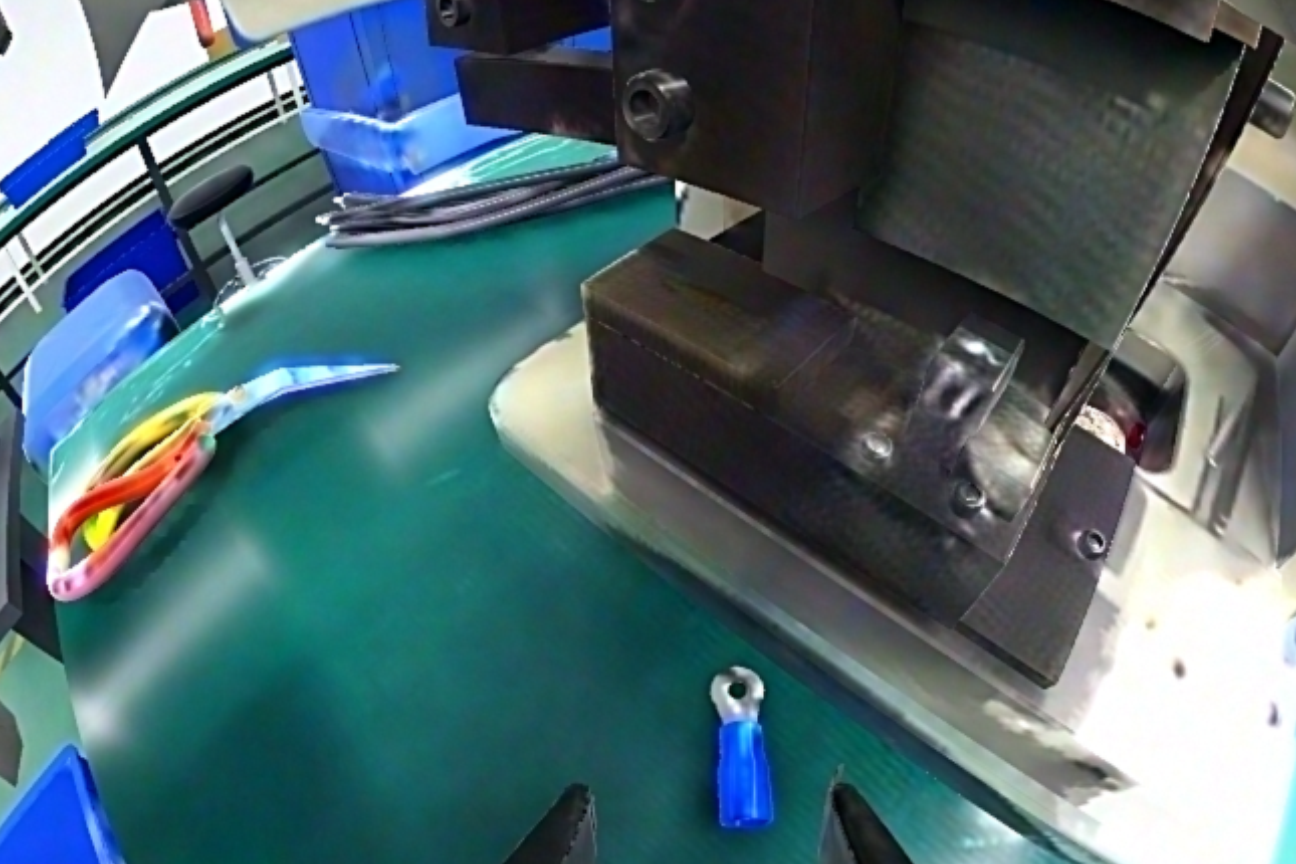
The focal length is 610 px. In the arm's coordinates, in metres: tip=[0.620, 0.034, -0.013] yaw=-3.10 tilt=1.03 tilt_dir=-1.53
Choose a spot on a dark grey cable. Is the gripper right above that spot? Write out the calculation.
Dark grey cable: at (346, 218)
Spot straight below the gripper: (710, 831)
Gap right in the image ≈ -0.224 m
Gap up in the image ≈ 0.283 m
Image right, in the arm's axes = (cos(yaw), sin(yaw)) = (cos(-3.10), sin(-3.10)) = (-0.999, -0.042)
Image up, in the arm's axes = (-sin(yaw), cos(yaw)) = (0.042, -0.999)
Move = gap right × image right + gap up × image up = -0.224 × (-0.999, -0.042) + 0.283 × (0.042, -0.999) = (0.236, -0.273) m
Goal = tip + move = (0.620, 0.034) + (0.236, -0.273) = (0.856, -0.239) m
Length of the move = √(0.236² + (-0.273)²) = 0.361 m
Lined up (within 0.02 m)? 0.361 ≥ 0.02, so no
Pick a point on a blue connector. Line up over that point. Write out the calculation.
Blue connector: at (748, 768)
Spot straight below the gripper: (710, 831)
Gap right in the image ≈ 0.009 m
Gap up in the image ≈ 0.015 m
Image right, in the arm's axes = (cos(yaw), sin(yaw)) = (cos(-3.10), sin(-3.10)) = (-0.999, -0.042)
Image up, in the arm's axes = (-sin(yaw), cos(yaw)) = (0.042, -0.999)
Move = gap right × image right + gap up × image up = 0.009 × (-0.999, -0.042) + 0.015 × (0.042, -0.999) = (-0.008, -0.015) m
Goal = tip + move = (0.620, 0.034) + (-0.008, -0.015) = (0.612, 0.019) m
Length of the move = √((-0.008)² + (-0.015)²) = 0.017 m
Lined up already (within 0.02 m)? 0.017 < 0.02, so yes
